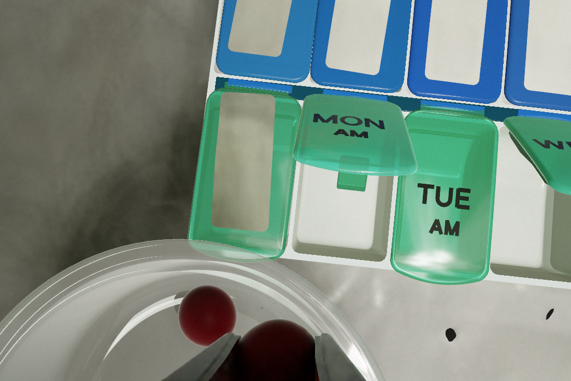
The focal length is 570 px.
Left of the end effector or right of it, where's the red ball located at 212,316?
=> Left.
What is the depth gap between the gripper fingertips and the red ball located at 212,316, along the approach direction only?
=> 35 millimetres.
